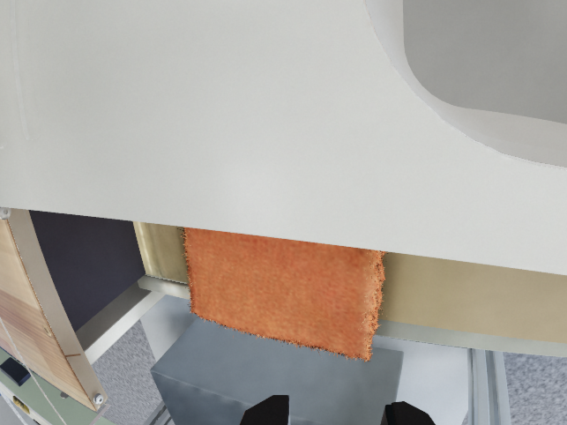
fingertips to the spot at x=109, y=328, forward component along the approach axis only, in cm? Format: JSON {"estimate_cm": 9.0}
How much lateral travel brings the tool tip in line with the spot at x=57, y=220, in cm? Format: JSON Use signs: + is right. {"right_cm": -12.8}
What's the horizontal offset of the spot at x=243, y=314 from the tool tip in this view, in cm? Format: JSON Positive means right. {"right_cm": -4.0}
